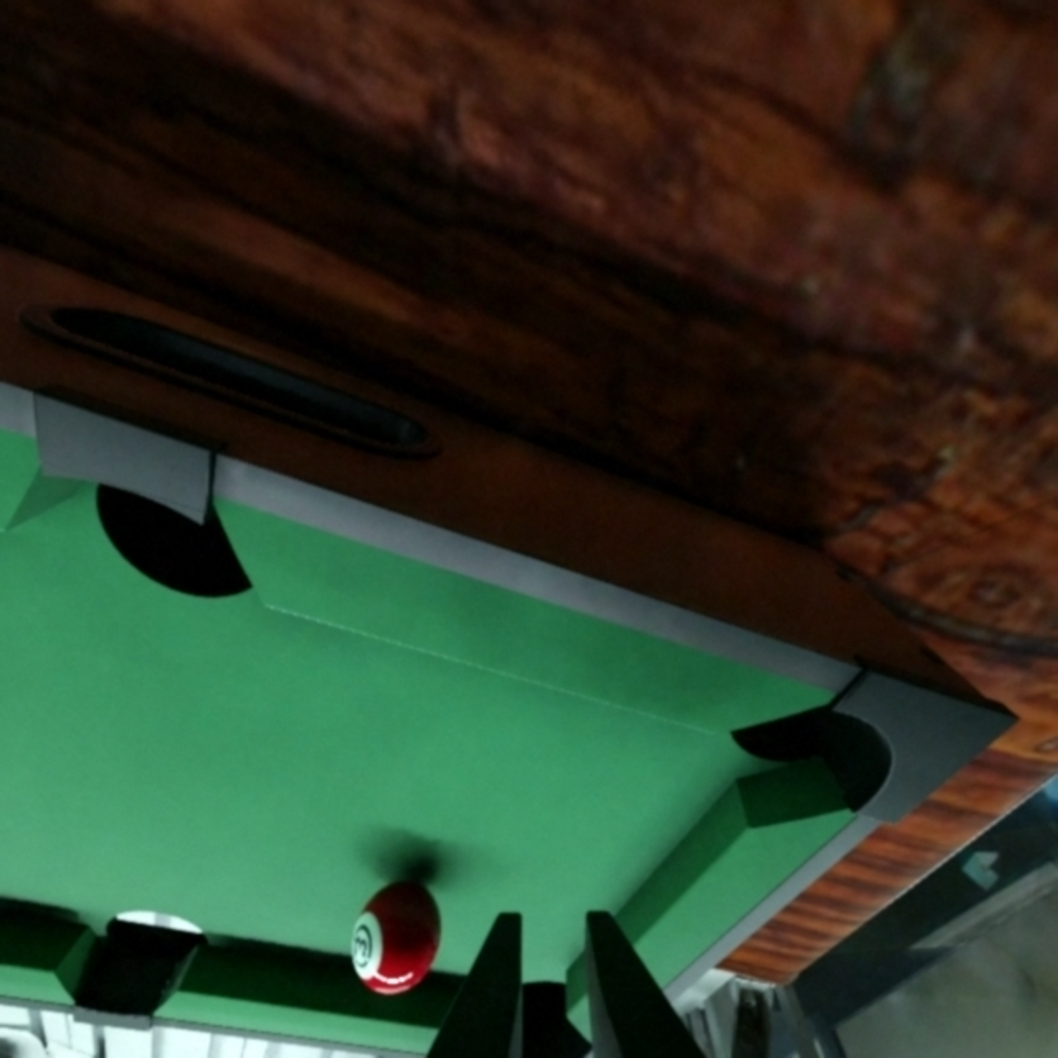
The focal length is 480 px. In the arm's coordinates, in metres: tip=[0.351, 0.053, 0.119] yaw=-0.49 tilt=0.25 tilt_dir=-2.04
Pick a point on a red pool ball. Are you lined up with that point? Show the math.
Red pool ball: at (397, 954)
Going straight down, the gripper lands at: (544, 716)
Offset right in the picture: about -0.039 m
Offset up in the picture: about -0.065 m
Picture right, in the arm's axes = (cos(yaw), sin(yaw)) = (cos(-0.49), sin(-0.49)) = (0.882, -0.471)
Picture up, in the arm's axes = (-sin(yaw), cos(yaw)) = (0.471, 0.882)
Move = offset right * picture right + offset up * picture up = -0.039 * (0.882, -0.471) + (-0.065) * (0.471, 0.882) = (-0.065, -0.039) m
Target = tip + move = (0.351, 0.053) + (-0.065, -0.039) = (0.286, 0.014) m
Distance to move = sqrt((-0.065)^2 + (-0.039)^2) = 0.076 m
Lined up (within 0.02 m)? 0.076 >= 0.02, so no
